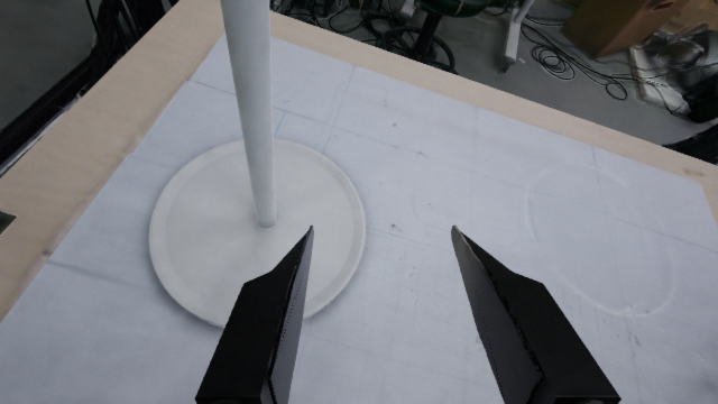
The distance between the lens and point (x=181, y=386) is 10.0 in.
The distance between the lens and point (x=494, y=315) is 3.0 in.
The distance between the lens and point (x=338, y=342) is 11.6 in.
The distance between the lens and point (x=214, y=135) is 14.6 in.
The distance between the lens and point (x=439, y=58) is 62.2 in.
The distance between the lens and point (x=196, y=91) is 15.5 in.
